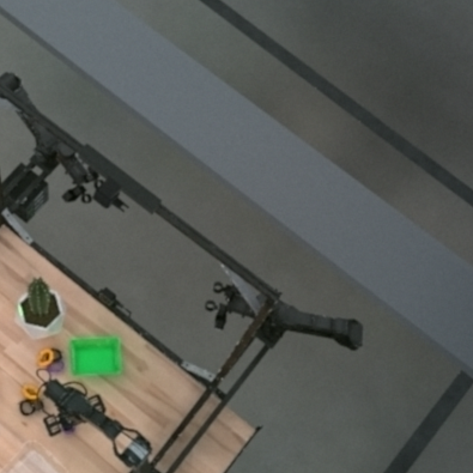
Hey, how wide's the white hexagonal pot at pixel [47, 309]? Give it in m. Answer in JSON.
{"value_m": 0.16}
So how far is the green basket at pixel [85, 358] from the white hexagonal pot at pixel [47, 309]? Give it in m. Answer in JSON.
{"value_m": 0.24}
